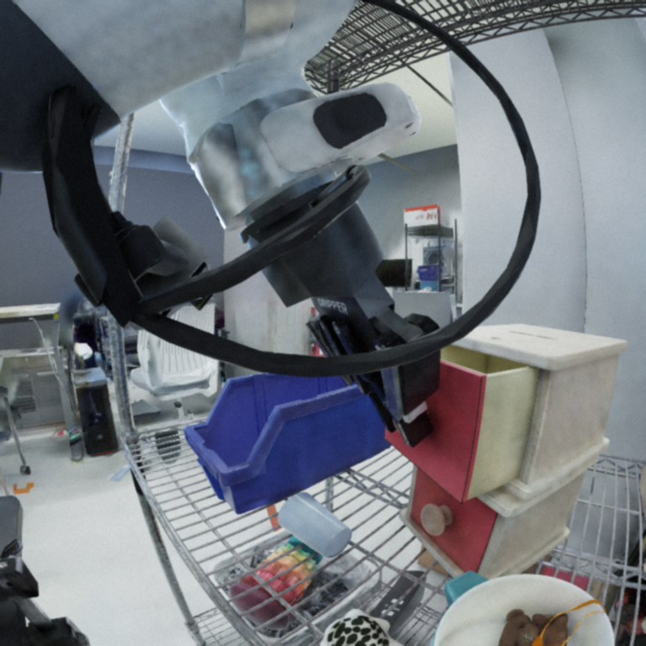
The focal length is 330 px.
Tell me the distance from the viewpoint to point x=126, y=447. No need to be exact.
Answer: 45 cm
How far away from the viewer does the brown toy at x=514, y=631 sit? No need to be exact.
Answer: 13 cm
Assess if point x=507, y=572 is at a larger distance from the camera than point x=200, y=290. Answer yes or no.
Answer: yes
Tell me the distance from the viewpoint to the light blue cup at x=316, y=531. No need to be exact.
Answer: 27 cm
Camera-to-point x=458, y=367 range? No need to be exact.
Answer: 20 cm
Which sits further from the lens, point x=288, y=97 or point x=558, y=509?
Answer: point x=558, y=509
Would you say point x=221, y=198 lies more than 30 cm from where the camera is? Answer yes or no.
Answer: no
Estimate the real-world distance between the light blue cup at x=316, y=531 and the brown toy at x=514, y=631. No need to be exact.
Answer: 20 cm
